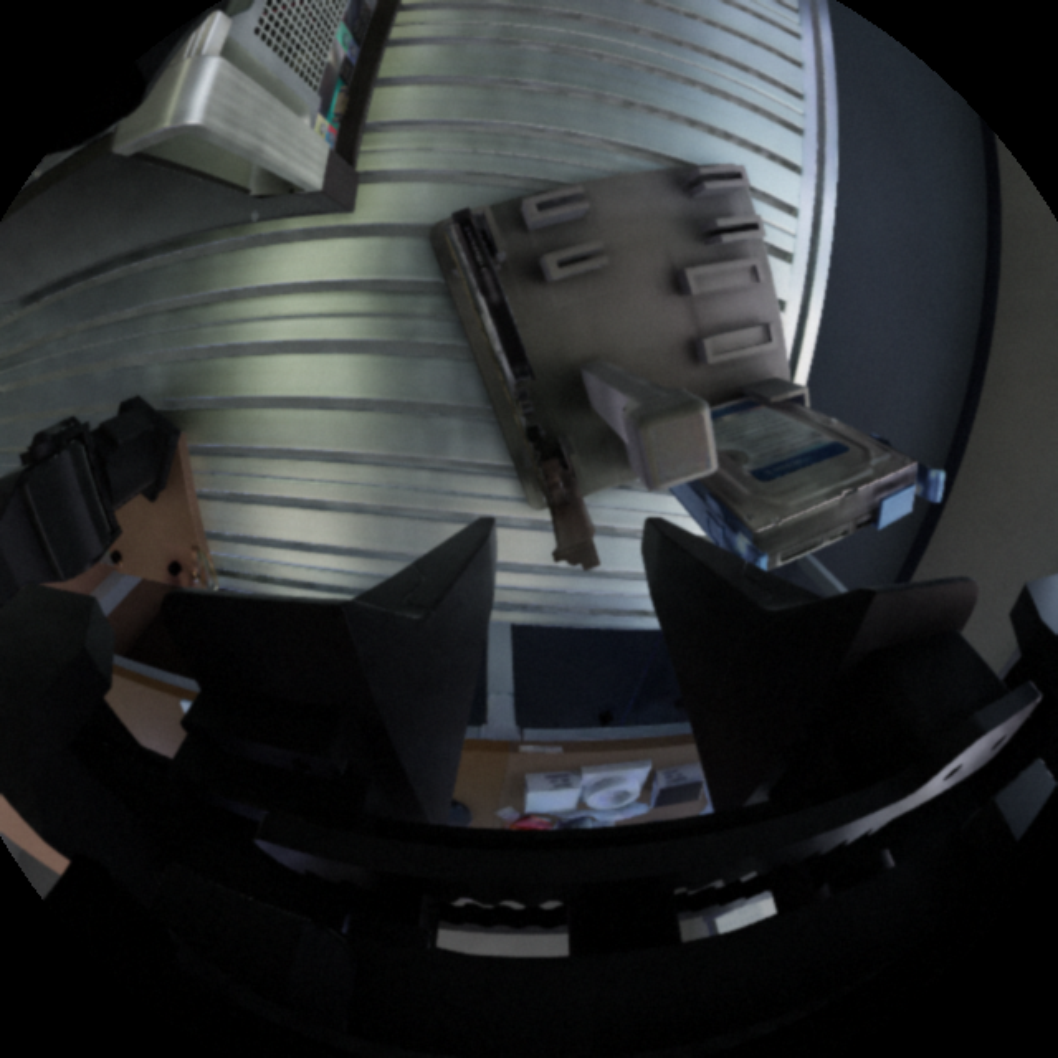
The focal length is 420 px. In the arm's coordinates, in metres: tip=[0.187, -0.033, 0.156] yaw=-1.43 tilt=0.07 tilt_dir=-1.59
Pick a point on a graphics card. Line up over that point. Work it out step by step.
Graphics card: at (571, 501)
Going straight down, the gripper lands at: (539, 432)
Offset right in the picture ≈ 0.017 m
Offset up in the picture ≈ -0.039 m
Picture right, in the arm's axes = (cos(yaw), sin(yaw)) = (cos(-1.43), sin(-1.43)) = (0.140, -0.990)
Picture up, in the arm's axes = (-sin(yaw), cos(yaw)) = (0.990, 0.140)
Move = offset right × picture right + offset up × picture up = 0.017 × (0.140, -0.990) + (-0.039) × (0.990, 0.140) = (-0.036, -0.022) m
Goal = tip + move = (0.187, -0.033) + (-0.036, -0.022) = (0.151, -0.055) m
Distance to move = √((-0.036)² + (-0.022)²) = 0.042 m
Lined up already (within 0.02 m)? 0.042 ≥ 0.02, so no
